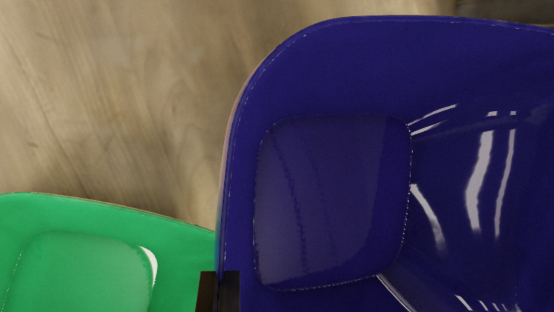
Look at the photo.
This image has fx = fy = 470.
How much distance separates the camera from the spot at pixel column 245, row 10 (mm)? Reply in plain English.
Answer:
It's about 357 millimeters away.
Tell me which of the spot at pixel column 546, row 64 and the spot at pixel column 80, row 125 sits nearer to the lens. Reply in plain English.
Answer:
The spot at pixel column 546, row 64 is closer.
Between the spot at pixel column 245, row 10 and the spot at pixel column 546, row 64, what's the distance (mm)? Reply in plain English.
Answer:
That's roughly 208 millimeters.
